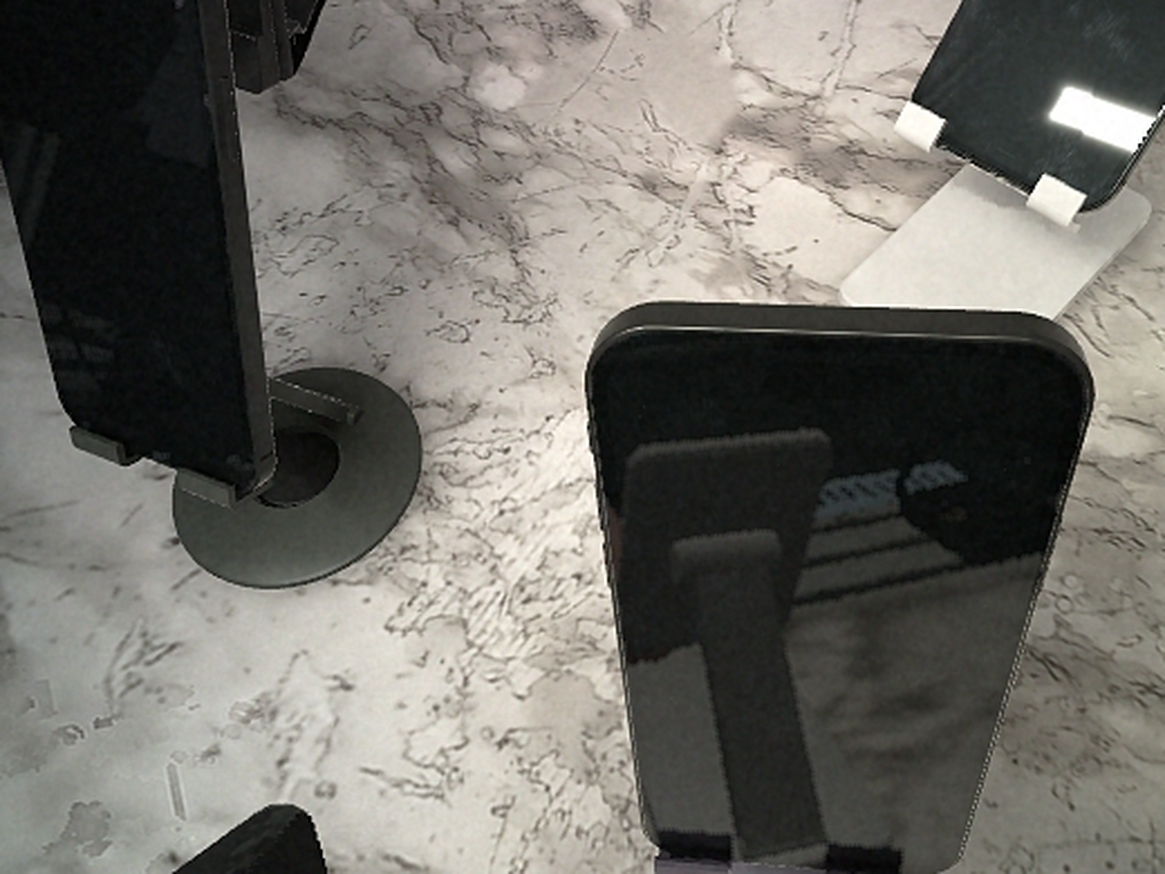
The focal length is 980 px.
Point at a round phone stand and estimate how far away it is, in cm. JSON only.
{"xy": [308, 512], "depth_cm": 32.1}
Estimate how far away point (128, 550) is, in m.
0.327
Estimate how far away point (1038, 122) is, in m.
0.292
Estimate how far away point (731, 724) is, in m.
0.190
